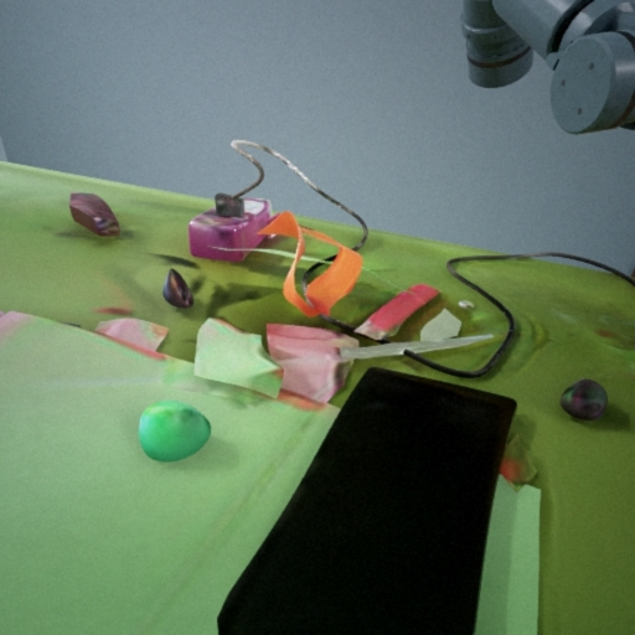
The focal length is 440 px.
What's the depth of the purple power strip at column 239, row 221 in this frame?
16.6 in
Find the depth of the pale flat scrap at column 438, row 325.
13.1 in
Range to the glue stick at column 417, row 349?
11.8 in
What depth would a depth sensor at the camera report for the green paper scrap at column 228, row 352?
10.7 in
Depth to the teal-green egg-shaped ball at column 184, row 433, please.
7.6 in
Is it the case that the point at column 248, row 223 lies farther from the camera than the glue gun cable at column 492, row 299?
yes
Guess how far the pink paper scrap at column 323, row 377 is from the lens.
10.6 in
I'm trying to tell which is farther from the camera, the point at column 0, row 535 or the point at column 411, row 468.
the point at column 411, row 468
